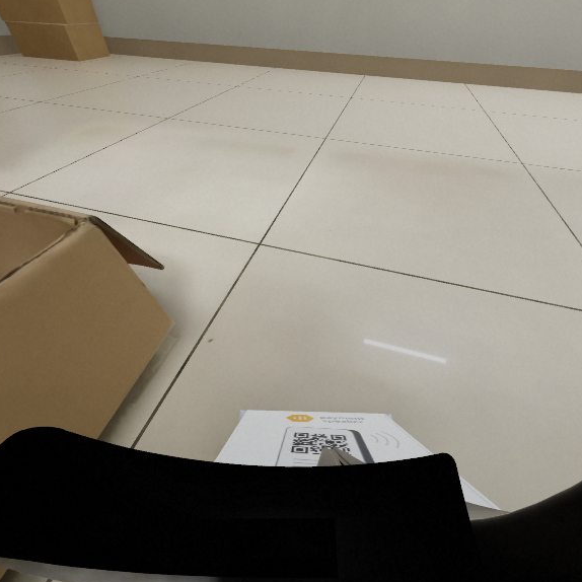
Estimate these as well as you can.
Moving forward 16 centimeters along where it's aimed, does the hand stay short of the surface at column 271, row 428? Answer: Nope
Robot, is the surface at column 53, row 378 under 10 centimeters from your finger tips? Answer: Nope
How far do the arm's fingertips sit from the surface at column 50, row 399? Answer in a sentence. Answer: The distance from the fingertips to the surface at column 50, row 399 is 24.2 centimeters.
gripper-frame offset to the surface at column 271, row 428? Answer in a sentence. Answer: In the tool frame, the offset from the fingertips to the surface at column 271, row 428 is 2.9 centimeters to the left, 6.0 centimeters down and 7.1 centimeters forward.
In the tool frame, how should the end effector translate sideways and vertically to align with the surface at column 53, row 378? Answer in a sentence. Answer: The in-plane displacement from the gripper axis to the surface at column 53, row 378 amounts to 20.9 centimeters to the left and 5.1 centimeters down.
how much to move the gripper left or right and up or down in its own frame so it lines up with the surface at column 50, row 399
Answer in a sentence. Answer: In gripper coordinates, pointing the fingers straight at the surface at column 50, row 399 calls for a shift of 20.9 centimeters to the left and 6.6 centimeters down.
